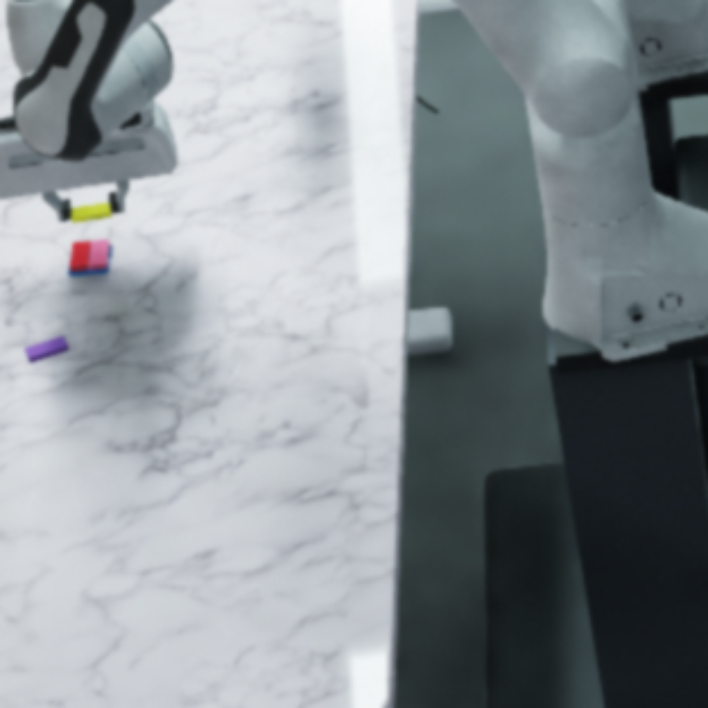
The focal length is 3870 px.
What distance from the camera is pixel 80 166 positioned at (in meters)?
4.036

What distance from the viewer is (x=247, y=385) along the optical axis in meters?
3.931

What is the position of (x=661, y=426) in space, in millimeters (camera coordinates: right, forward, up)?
(312, 3932, -74)

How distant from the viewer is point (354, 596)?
3.663 metres

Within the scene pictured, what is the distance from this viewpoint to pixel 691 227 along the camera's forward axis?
3.847 metres

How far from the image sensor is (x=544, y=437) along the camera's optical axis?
4.944 m

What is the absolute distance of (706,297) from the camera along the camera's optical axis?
3847 millimetres

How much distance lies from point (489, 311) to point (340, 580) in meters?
1.515

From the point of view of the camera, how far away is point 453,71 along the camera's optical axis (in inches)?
220.61

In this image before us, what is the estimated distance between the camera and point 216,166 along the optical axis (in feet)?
13.887

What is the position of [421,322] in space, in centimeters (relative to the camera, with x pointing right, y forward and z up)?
(9.0, 511.7, 4.2)

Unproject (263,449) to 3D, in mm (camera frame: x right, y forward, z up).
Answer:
(-90, 3850, -94)

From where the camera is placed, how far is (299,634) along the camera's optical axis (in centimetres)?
363.4

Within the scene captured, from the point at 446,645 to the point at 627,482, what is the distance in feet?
2.457
